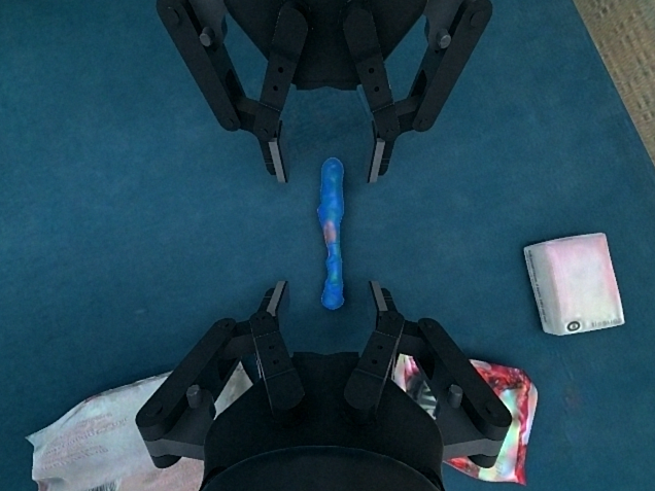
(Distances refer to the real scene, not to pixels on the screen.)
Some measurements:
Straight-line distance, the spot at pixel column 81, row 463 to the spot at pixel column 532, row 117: 469 millimetres.
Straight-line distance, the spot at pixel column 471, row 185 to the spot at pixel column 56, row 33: 407 millimetres.
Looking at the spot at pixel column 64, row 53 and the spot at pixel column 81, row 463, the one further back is the spot at pixel column 64, row 53.
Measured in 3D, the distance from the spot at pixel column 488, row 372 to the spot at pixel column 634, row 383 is 146 millimetres.
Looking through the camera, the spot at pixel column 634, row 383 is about 216 millimetres away.
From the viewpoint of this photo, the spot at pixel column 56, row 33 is 245 millimetres away.
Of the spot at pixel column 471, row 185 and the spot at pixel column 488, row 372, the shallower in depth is the spot at pixel column 488, row 372.
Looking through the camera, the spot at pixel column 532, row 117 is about 231 millimetres away.
